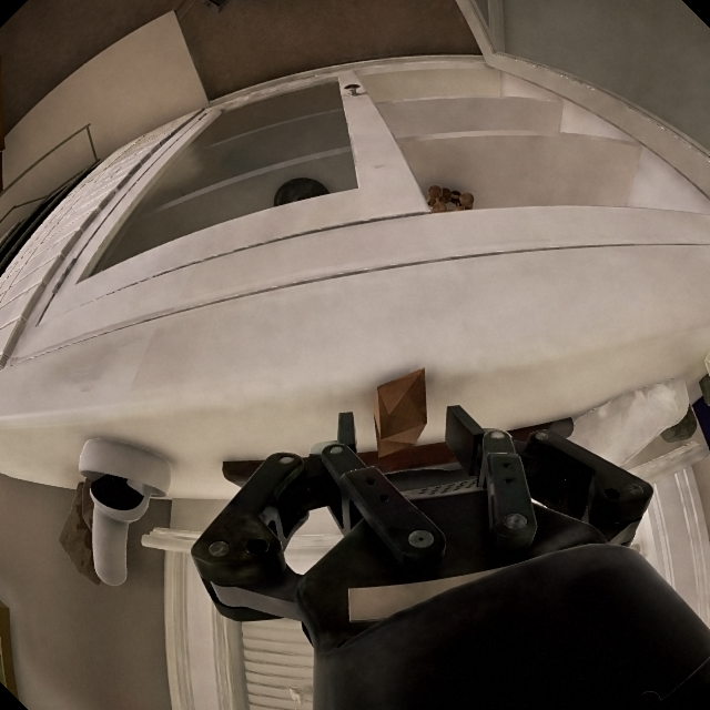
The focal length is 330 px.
Estimate how far from the lens the cabinet seen at 175,211 is. Roughly 37.9 centimeters from the viewpoint.
Estimate how far from the lens the white hand controller seen at 118,484 is. Roughly 24.6 centimeters from the viewpoint.
Estimate how far from the lens the spot at pixel 469,2 is. Roughly 52.2 centimeters from the viewpoint.
Estimate how far from the lens the spot at pixel 406,53 is. Roughly 79.8 centimeters from the viewpoint.
Estimate how far from the lens the white crumpled sheet seen at 642,407 is. Roughly 21.4 centimeters from the viewpoint.
Estimate how far from the lens the spot at pixel 139,571 is. Roughly 37.3 centimeters from the viewpoint.
Compute the depth of the spot at pixel 300,312 in camera coordinates. The camera is 20.1 centimeters from the spot at pixel 300,312.
Can you tell how far the spot at pixel 251,446 is from the camera? It's roughly 23.2 centimeters from the lens.
